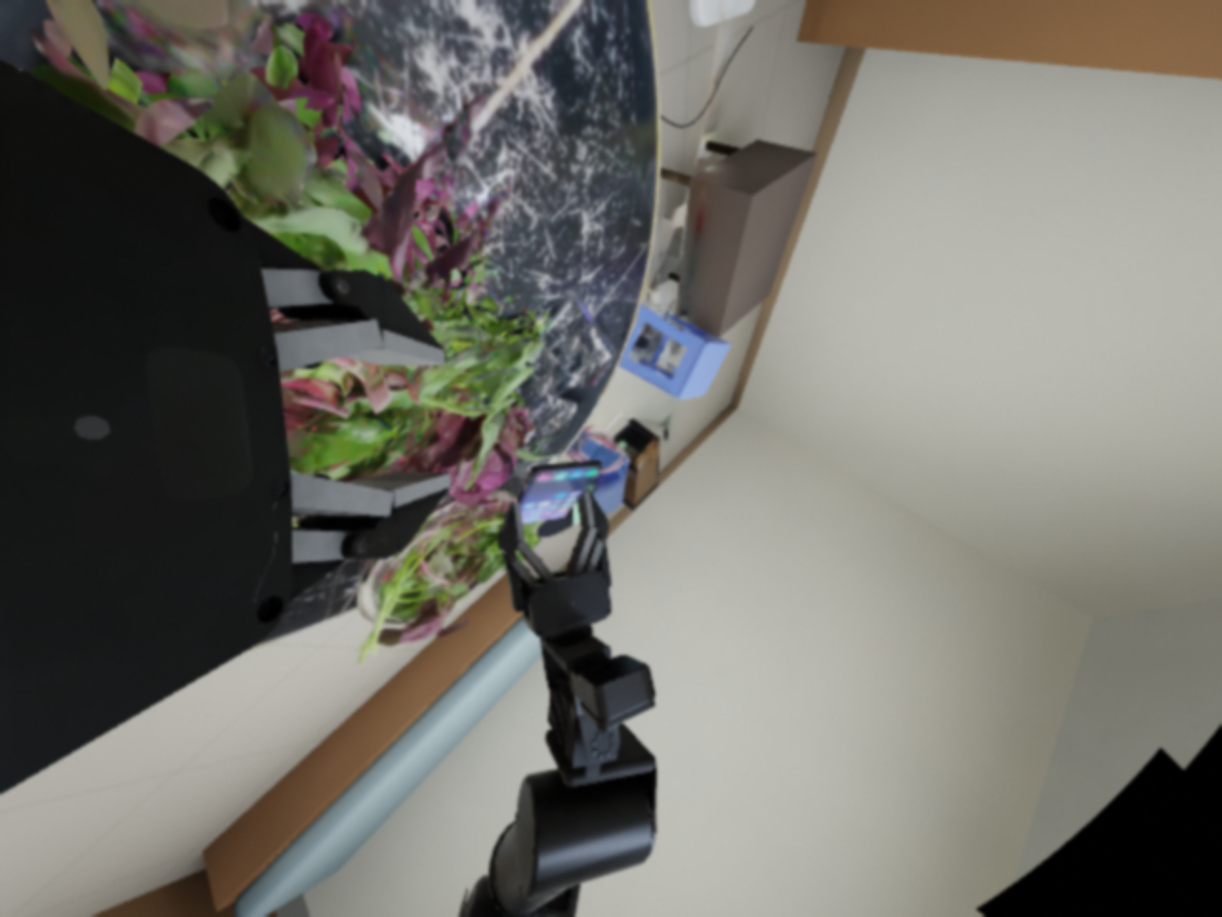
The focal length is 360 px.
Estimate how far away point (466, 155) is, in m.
0.285
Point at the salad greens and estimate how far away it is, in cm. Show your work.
Position in the image: (464, 556)
Opposite edges: (391, 645), (496, 498)
Apparent size = √((496 − 391)² + (645 − 498)²) = 181 px
Physical size ≈ 24.3 cm
Depth = focal length × physical size ÷ apparent size = 360 × 24.3 ÷ 181 = 48.3 cm
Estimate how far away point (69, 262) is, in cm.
4.3
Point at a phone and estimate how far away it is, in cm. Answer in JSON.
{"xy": [566, 480], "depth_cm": 33.2}
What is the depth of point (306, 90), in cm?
18.6
